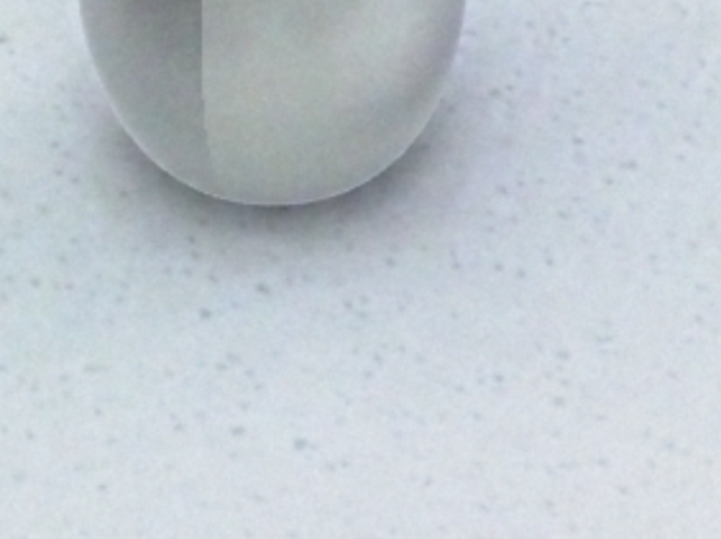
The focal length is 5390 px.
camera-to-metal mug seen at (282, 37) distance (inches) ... 46
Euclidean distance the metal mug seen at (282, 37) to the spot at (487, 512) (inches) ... 4
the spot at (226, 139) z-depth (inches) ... 47
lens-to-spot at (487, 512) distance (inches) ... 45
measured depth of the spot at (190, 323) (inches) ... 47
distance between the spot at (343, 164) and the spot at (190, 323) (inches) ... 2
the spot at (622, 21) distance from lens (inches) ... 50
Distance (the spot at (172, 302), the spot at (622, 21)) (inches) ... 5
